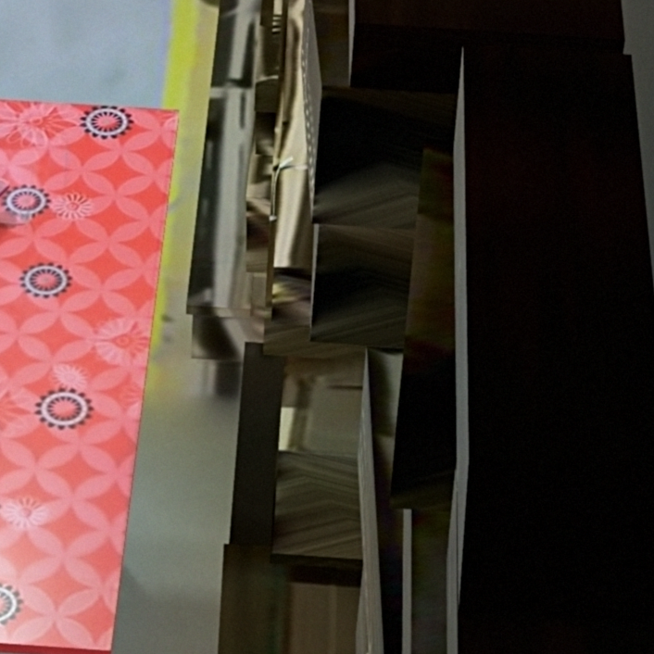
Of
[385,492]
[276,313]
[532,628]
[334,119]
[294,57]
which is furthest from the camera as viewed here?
[294,57]

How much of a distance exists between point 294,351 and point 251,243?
109.3 cm

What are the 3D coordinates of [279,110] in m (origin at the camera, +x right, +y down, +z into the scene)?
(-0.059, -0.269, 3.643)

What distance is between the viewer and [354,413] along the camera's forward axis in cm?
336.4

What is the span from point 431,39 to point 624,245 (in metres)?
0.432

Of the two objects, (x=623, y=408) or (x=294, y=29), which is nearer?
(x=623, y=408)

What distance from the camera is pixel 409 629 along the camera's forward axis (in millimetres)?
2625

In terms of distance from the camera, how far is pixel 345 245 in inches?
124.61

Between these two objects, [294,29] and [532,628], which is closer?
[532,628]

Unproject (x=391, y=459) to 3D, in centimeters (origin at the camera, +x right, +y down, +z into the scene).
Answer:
(6.5, 13.3, 293.4)

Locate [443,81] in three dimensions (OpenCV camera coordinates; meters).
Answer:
(0.122, -0.257, 3.066)

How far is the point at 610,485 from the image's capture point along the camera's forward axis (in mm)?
2454

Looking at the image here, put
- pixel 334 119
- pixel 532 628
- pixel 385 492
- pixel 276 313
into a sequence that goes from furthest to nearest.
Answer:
1. pixel 276 313
2. pixel 334 119
3. pixel 385 492
4. pixel 532 628

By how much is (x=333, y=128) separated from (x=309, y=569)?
68.1 cm

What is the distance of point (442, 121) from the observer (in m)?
3.093

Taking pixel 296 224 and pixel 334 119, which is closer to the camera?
pixel 334 119

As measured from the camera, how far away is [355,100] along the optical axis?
3084 millimetres

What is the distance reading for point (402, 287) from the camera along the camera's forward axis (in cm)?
318.8

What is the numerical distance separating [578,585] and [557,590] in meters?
0.018

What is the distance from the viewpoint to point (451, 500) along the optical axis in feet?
8.881

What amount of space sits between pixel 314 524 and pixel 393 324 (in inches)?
11.31

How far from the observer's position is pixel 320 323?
321.3 centimetres

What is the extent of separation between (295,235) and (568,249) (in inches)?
28.10
